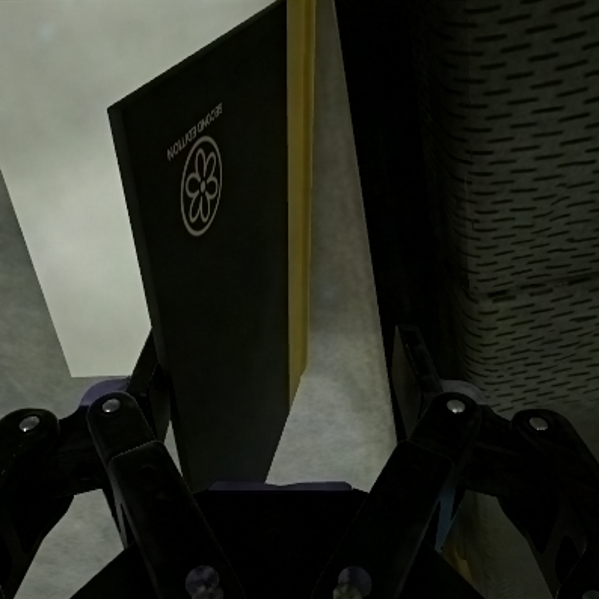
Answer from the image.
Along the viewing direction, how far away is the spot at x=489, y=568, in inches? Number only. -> 32
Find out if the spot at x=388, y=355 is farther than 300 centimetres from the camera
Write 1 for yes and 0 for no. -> 0
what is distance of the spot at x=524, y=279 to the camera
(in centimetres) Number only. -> 48
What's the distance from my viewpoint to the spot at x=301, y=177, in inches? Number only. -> 11
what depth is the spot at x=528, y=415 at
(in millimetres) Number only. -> 136
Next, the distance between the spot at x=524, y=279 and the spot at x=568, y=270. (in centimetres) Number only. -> 4
